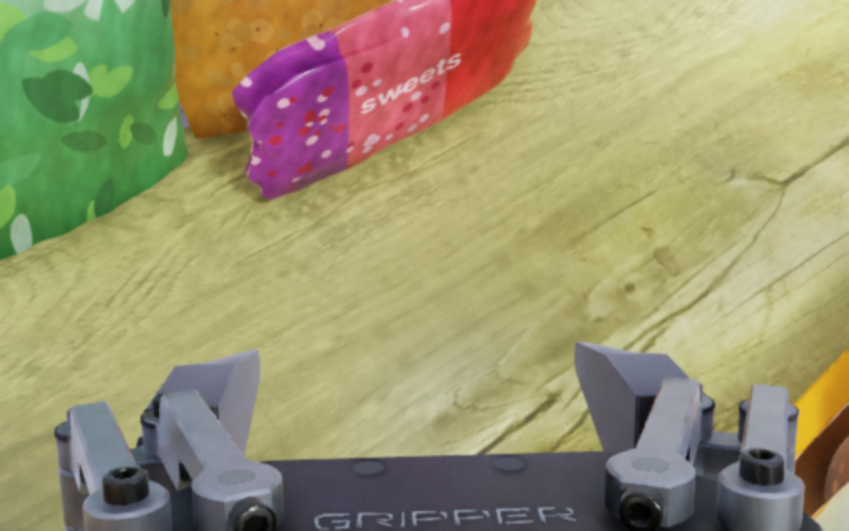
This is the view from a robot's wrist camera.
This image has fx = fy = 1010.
Input: right of the claw: the purple red packet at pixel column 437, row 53?
1) Yes
2) No
Output: 1) Yes
Input: Say how the jaws should travel, in their own frame, to arrive at the spot at pixel column 301, row 144.
1) 43 mm left, 26 mm up, 221 mm forward
2) 43 mm left, 26 mm down, 221 mm forward
3) 43 mm right, 26 mm down, 221 mm forward
4) 43 mm right, 26 mm up, 221 mm forward
Output: 1) 43 mm left, 26 mm up, 221 mm forward
Input: Which way is the spot at pixel column 31, row 225, left or right of the gripper jaws?
1) right
2) left
Output: 2) left
Input: Tell me how to nudge the arm so it's aiming right at the spot at pixel column 236, row 89.
1) 68 mm right, 51 mm down
2) 68 mm right, 51 mm up
3) 68 mm left, 51 mm down
4) 68 mm left, 51 mm up
Output: 4) 68 mm left, 51 mm up
